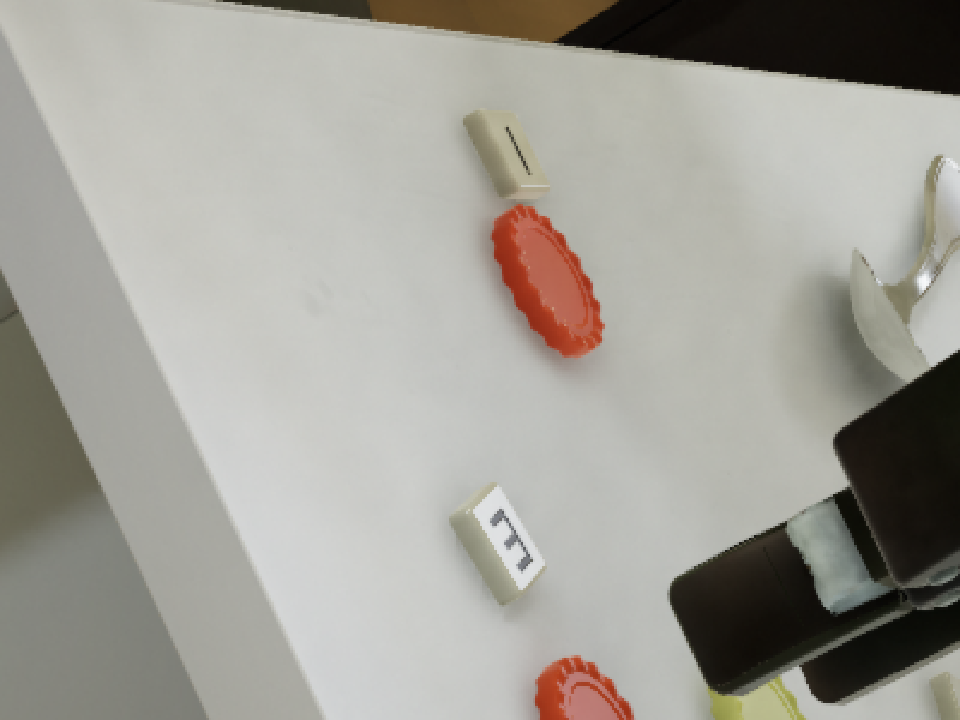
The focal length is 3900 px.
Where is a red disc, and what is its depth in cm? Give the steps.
Location: (555, 270)
Edge pixels: (511, 208), (584, 354)
Size in the image = sqrt((584 - 511)^2 + (354 - 208)^2) = 163 px
Real size ≈ 3.2 cm
Distance from the camera = focal length * real size / size in the image = 3900 * 3.2 / 163 = 76.6 cm
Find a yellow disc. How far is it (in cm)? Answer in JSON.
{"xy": [766, 718], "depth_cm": 75.4}
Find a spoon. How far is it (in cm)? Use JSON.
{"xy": [958, 200], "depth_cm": 106.9}
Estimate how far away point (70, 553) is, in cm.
68.4
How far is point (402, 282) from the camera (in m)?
0.72
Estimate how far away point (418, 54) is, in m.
0.78
